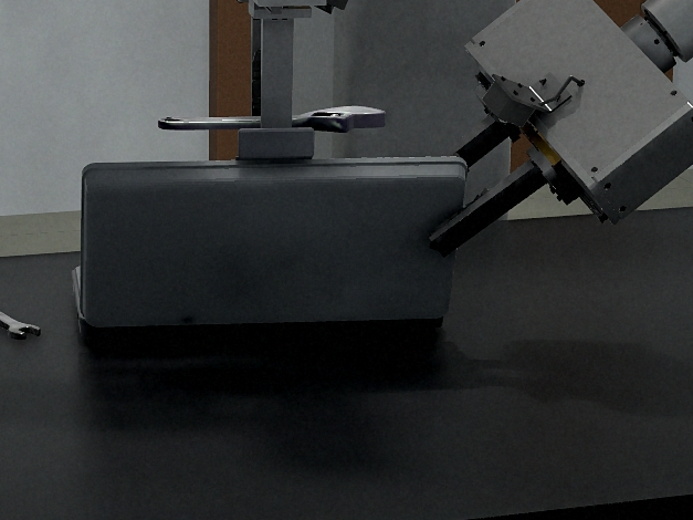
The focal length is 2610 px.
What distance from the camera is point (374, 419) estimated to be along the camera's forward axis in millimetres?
1576

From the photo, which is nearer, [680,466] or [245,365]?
[680,466]

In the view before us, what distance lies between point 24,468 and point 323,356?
27.7 centimetres

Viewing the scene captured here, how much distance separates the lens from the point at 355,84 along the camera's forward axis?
6.717 ft

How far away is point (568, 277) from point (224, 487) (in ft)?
1.654

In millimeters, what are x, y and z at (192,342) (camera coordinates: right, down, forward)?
(-101, 54, 1723)

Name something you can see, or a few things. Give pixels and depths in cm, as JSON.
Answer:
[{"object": "silver adjustable wrench", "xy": [327, 123], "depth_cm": 172.9}, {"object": "grey tool case", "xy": [185, 221], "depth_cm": 164.1}]

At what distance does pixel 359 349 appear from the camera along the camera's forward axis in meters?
1.715

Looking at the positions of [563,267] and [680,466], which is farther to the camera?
[563,267]

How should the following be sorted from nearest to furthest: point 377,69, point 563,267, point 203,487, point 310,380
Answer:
point 203,487 → point 310,380 → point 563,267 → point 377,69

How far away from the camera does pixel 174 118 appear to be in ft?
5.709

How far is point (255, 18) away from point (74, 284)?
0.797 feet

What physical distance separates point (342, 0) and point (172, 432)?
335 mm

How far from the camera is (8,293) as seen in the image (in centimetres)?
182.7

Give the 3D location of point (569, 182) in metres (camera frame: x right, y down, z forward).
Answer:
(0.141, -0.049, 1.647)

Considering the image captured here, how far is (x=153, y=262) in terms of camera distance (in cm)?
165.9

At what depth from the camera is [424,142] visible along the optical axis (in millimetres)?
2077

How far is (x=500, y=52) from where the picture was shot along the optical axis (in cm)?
169.8
